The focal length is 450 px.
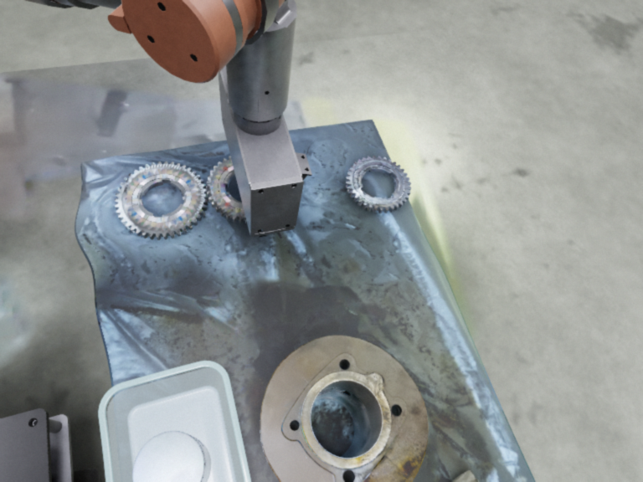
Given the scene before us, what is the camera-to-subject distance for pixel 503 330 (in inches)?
50.58

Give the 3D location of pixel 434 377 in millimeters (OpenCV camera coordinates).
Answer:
(124, 150, 489)

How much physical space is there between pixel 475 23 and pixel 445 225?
1.04 meters

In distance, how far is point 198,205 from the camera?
1.761 ft

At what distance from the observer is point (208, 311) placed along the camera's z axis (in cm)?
49.0

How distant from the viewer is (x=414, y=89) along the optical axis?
5.510 ft

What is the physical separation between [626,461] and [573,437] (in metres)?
0.15

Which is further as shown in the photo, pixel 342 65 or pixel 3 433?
pixel 342 65

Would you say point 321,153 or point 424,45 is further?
point 424,45

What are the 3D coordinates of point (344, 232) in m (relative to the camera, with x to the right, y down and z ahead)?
(0.029, -0.011, 0.557)

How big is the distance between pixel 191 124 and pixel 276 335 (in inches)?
45.78

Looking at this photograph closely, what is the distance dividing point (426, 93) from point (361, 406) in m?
1.49

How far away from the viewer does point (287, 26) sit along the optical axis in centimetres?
28.6

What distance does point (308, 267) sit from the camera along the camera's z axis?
52.9 cm

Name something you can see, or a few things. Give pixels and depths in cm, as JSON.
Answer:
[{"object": "brown metal cylinder", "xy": [389, 458], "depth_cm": 34.4}, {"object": "metal gear", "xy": [227, 207], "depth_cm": 51.1}]

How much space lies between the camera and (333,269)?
20.97 inches

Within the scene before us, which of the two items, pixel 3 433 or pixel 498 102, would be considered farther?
pixel 498 102

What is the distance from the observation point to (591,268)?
1419 mm
